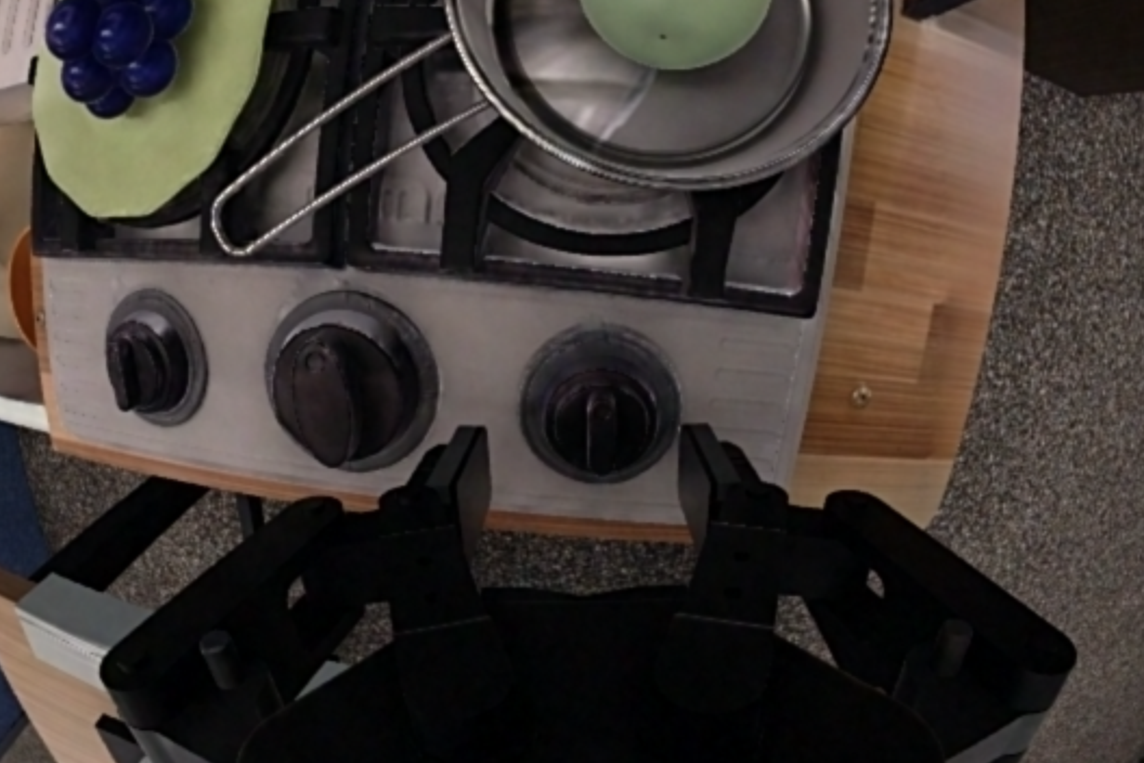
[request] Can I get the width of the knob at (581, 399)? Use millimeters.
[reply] 35
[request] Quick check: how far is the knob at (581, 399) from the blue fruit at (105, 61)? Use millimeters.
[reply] 161
